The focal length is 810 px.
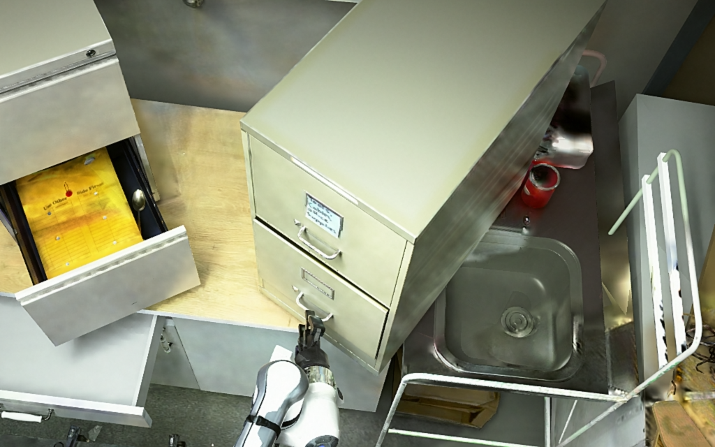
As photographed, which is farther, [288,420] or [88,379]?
[88,379]

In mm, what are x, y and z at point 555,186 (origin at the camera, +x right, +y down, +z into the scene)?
(537, -99, 2190)

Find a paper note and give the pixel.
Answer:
[331,221]

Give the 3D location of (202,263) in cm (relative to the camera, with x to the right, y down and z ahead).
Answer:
(-40.9, 10.6, 213.5)

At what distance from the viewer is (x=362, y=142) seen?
4.662 feet

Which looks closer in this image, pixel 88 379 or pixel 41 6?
pixel 41 6

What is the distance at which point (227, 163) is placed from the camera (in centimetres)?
228.3

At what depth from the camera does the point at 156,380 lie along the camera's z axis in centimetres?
273.0

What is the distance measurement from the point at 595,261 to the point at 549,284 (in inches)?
6.55

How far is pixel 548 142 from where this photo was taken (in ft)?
7.376

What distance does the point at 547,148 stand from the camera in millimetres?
2253

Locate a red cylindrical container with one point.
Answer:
(542,184)

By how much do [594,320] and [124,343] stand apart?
1.253 m

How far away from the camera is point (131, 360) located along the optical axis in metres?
2.148

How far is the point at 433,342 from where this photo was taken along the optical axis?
2078 millimetres

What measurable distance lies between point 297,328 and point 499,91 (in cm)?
87.5

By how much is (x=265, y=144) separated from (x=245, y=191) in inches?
32.45

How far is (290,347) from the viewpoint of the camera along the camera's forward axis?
2.268m

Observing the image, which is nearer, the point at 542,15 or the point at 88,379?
the point at 542,15
